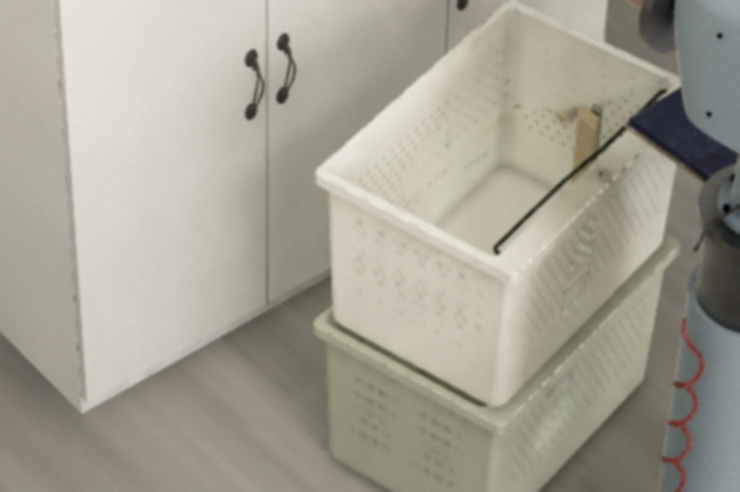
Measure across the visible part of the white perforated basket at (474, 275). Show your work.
True span ≈ 61.5 cm
Edges: (360, 336), (638, 58)
Span in pixels = √((638 − 360)² + (336 − 58)²) = 393 px
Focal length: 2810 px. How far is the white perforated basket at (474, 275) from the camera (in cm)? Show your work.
Depth = focal length × true span ÷ span in pixels = 2810 × 61.5 ÷ 393 = 439.7 cm
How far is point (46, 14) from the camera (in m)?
4.17
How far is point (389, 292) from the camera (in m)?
4.31
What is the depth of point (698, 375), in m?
3.77
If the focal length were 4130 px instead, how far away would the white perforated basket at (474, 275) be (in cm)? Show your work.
Depth = focal length × true span ÷ span in pixels = 4130 × 61.5 ÷ 393 = 646.3 cm
